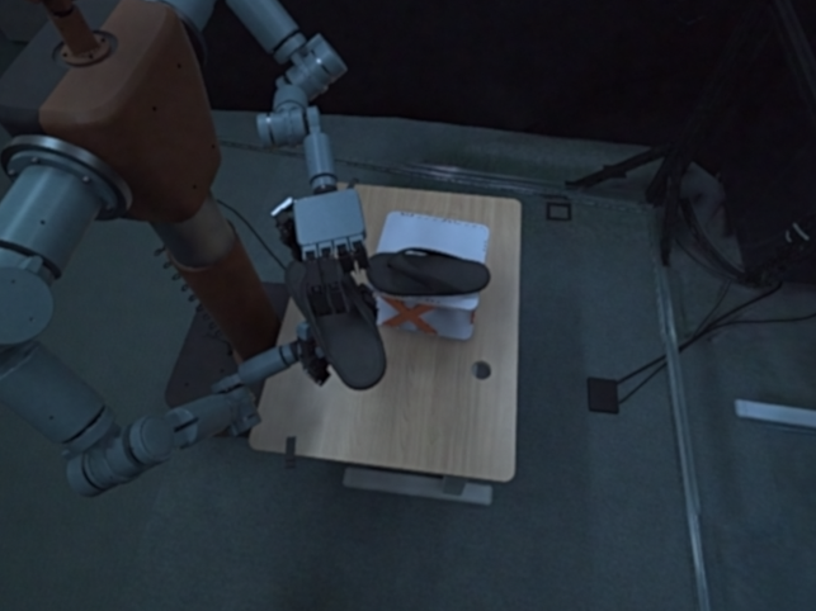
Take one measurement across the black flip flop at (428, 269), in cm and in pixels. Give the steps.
Real size ~ 11.4 cm
Edges: (428, 248), (428, 296)
Size in the image = 296 - 248 = 48 px
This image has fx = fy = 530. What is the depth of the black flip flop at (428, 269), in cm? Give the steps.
Depth = focal length * real size / size in the image = 530 * 11.4 / 48 = 125.9 cm
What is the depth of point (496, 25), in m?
2.142
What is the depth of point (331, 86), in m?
2.501
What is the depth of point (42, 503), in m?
1.671
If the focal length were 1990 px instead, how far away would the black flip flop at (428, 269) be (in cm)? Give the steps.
Depth = focal length * real size / size in the image = 1990 * 11.4 / 48 = 472.6 cm
